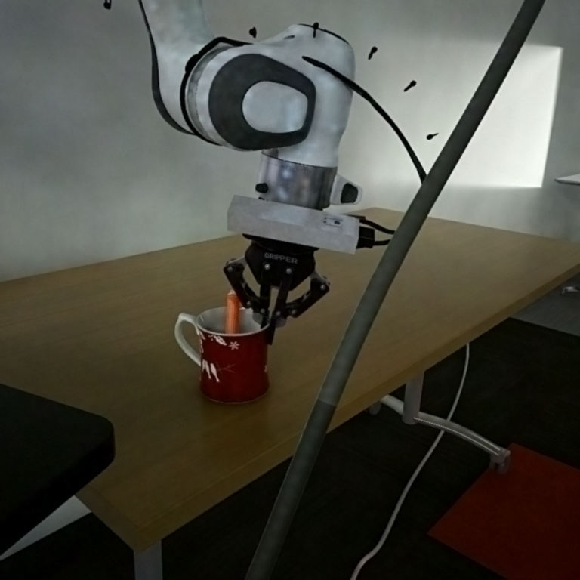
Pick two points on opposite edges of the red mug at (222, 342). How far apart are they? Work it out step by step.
Real size ≈ 12.6 cm
Edge pixels: (222, 306), (222, 402)
Apparent size = 402 - 306 = 96 px
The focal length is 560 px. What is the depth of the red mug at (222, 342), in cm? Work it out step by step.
Distance from the camera = focal length * real size / apparent size = 560 * 12.6 / 96 = 73.5 cm
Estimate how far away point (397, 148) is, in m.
2.071
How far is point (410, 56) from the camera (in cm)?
198.9
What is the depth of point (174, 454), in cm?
59.2
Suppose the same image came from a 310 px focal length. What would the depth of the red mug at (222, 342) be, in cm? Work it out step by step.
Distance from the camera = focal length * real size / apparent size = 310 * 12.6 / 96 = 40.7 cm
